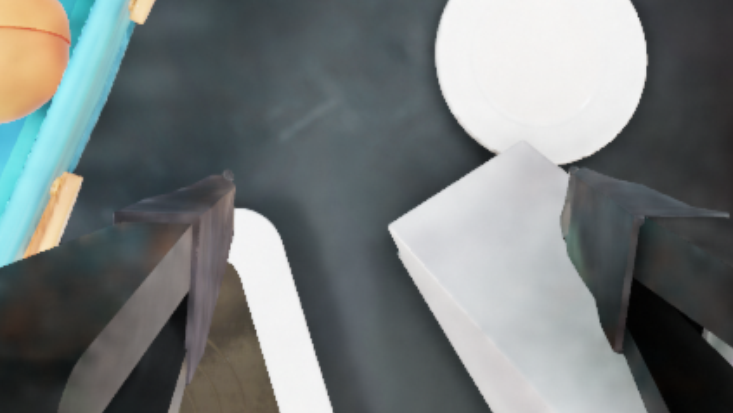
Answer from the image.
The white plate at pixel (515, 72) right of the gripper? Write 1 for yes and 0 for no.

1

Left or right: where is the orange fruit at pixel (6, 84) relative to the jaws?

left

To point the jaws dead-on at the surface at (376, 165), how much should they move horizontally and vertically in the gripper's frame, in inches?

right: 0.3 inches, down: 5.1 inches

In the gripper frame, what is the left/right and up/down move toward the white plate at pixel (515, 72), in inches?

right: 2.8 inches, down: 3.8 inches

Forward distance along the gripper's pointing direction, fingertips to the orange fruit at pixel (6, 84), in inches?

~6.2 inches

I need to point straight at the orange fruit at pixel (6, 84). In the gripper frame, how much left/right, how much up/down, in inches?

left: 5.3 inches, down: 2.5 inches

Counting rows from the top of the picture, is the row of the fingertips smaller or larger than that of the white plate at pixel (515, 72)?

larger

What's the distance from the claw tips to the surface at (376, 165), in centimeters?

~24.0 centimeters

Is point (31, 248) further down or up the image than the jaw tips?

down

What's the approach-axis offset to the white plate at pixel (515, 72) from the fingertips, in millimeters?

~230 millimeters

